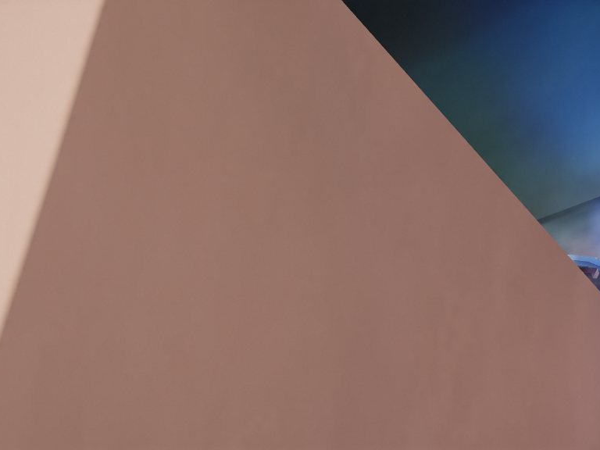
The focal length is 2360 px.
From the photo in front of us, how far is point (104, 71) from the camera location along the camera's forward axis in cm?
73.8

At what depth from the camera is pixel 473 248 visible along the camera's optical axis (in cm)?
90.5

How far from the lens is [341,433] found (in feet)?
2.64

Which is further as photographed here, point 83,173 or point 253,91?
point 253,91

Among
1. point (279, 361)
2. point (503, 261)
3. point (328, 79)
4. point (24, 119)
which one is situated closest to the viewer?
point (24, 119)

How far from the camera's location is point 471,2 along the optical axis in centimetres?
118.9

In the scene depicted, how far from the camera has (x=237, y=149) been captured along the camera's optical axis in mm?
790

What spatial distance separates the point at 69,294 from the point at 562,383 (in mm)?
299

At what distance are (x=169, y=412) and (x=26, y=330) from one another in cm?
6.7

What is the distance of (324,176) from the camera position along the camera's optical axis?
2.723 ft

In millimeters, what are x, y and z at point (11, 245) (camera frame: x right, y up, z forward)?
(-85, -6, 693)

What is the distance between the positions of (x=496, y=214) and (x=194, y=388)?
8.66 inches

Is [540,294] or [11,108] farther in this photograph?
[540,294]

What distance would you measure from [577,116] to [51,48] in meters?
0.41

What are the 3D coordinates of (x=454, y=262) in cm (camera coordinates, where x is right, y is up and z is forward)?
(5.8, -1.4, 89.2)

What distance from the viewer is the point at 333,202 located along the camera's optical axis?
83.2cm

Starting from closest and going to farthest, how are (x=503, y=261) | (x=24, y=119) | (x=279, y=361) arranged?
(x=24, y=119)
(x=279, y=361)
(x=503, y=261)

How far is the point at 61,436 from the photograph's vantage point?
0.69 metres

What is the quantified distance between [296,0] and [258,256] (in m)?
0.10

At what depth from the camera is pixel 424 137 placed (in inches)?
35.11

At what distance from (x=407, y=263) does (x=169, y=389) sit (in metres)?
0.16

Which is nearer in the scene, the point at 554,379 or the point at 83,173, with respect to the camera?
the point at 83,173

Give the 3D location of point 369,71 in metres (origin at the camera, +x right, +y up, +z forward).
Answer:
(0.025, 0.056, 0.868)
